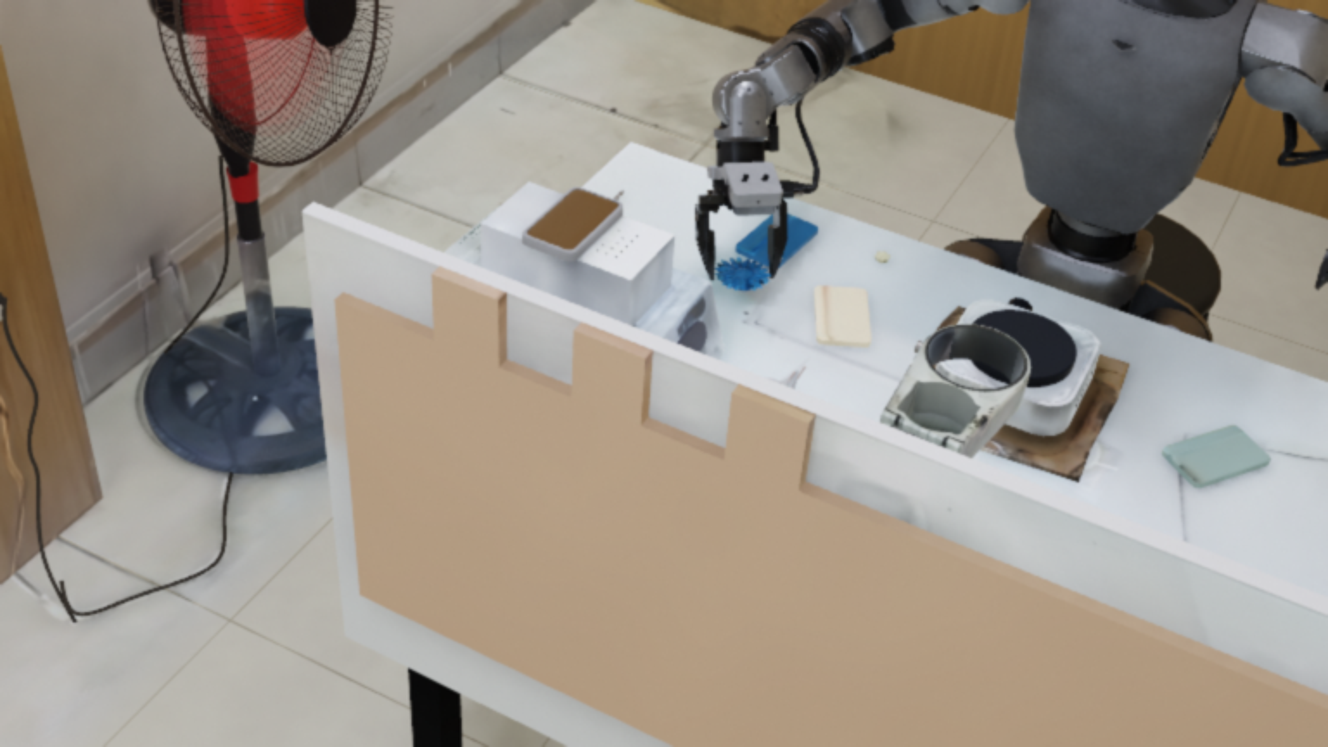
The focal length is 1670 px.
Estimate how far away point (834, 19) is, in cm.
170.6
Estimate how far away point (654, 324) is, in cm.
156.2
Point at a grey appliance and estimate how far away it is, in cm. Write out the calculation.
Location: (932, 421)
Edges: (911, 362), (1013, 413)
Apparent size = sqrt((1013 - 911)^2 + (413 - 362)^2) = 114 px
Real size ≈ 9.0 cm
Distance from the camera = focal length * real size / apparent size = 1670 * 9.0 / 114 = 131.8 cm
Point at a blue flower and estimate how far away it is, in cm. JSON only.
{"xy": [746, 272], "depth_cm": 171.0}
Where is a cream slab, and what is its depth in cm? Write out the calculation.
Location: (853, 331)
Edges: (814, 316), (869, 316)
Apparent size = 869 - 814 = 55 px
Real size ≈ 5.7 cm
Distance from the camera = focal length * real size / apparent size = 1670 * 5.7 / 55 = 173.1 cm
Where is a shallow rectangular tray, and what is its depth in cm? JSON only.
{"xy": [561, 236], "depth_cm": 154.0}
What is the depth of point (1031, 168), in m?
1.75
